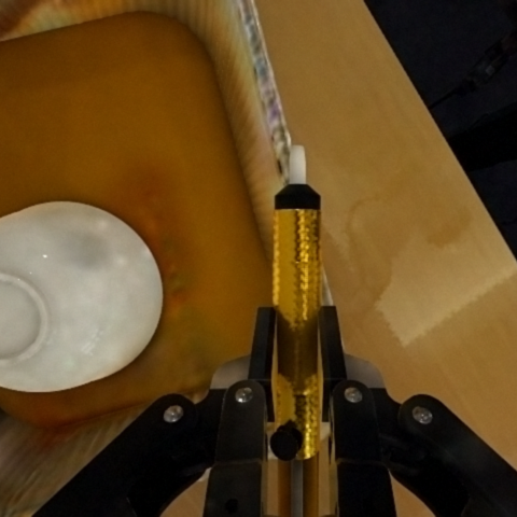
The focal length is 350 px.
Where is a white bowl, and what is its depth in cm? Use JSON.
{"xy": [21, 310], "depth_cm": 18.0}
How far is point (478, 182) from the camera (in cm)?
108.6
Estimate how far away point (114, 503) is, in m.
0.079
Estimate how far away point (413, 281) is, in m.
0.265
